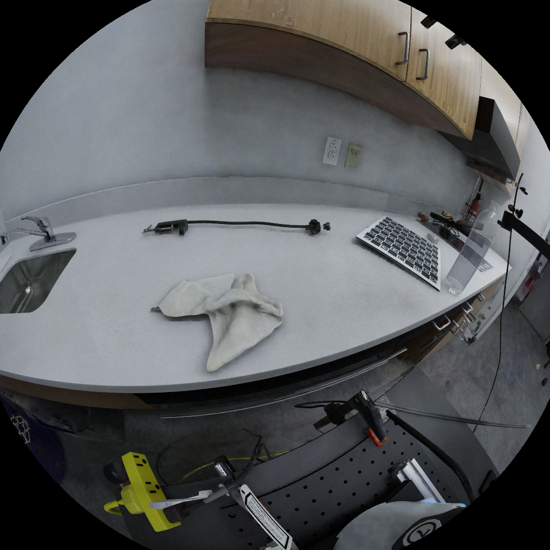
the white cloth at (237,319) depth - 11.0 inches.
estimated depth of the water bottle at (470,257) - 14.8 inches.
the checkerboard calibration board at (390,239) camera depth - 24.2 inches.
